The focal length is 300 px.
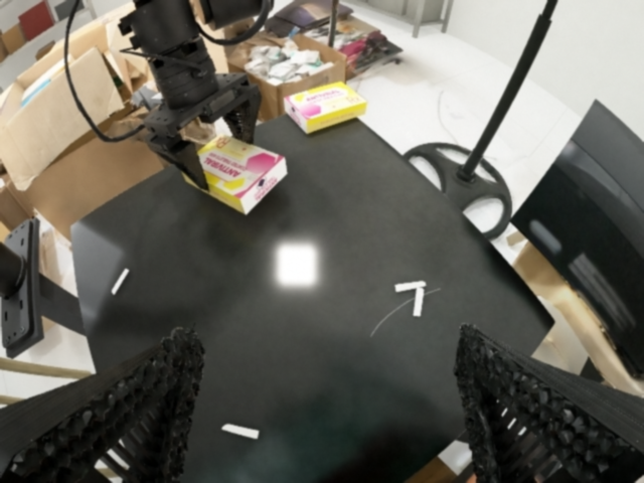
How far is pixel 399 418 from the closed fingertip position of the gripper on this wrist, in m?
0.19

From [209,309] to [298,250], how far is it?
110 millimetres

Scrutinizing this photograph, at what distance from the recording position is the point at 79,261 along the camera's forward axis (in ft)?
0.97

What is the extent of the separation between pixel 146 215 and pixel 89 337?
0.17 meters

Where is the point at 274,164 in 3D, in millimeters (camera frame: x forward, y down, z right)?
(305, -82, -51)

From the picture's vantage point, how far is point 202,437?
211 millimetres

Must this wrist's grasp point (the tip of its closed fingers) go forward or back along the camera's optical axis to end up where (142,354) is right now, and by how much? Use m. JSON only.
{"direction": "back", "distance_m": 0.027}

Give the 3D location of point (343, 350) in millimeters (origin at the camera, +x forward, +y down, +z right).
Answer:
(258, 100, 20)

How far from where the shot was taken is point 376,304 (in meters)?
0.28

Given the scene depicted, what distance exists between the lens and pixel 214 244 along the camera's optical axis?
0.31 metres

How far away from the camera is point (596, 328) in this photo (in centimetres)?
28.2

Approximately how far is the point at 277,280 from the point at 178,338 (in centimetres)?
21.1

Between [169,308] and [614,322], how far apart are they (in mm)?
547

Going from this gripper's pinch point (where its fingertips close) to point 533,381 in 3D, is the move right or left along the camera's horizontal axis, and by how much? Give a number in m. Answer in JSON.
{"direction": "right", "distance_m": 0.046}

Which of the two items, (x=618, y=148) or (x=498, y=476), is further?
(x=618, y=148)

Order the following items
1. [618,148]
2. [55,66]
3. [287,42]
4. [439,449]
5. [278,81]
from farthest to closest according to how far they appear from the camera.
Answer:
[287,42] > [278,81] > [55,66] > [618,148] > [439,449]

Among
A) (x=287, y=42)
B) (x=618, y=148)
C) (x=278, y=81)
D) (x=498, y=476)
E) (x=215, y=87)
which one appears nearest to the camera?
(x=498, y=476)

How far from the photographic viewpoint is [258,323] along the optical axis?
0.27 m

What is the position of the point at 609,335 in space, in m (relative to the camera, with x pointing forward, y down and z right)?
(0.261, 0.131, 0.401)

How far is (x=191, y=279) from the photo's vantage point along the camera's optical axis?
0.29 m

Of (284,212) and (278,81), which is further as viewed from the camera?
(278,81)

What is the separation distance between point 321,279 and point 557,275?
13.44 inches

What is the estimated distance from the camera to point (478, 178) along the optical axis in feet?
2.84

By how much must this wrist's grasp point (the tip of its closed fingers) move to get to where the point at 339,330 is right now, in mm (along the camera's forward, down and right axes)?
(173, 47, 15)

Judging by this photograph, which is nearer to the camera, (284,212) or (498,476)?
(498,476)

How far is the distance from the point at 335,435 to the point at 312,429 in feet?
0.07

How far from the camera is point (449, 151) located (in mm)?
1003
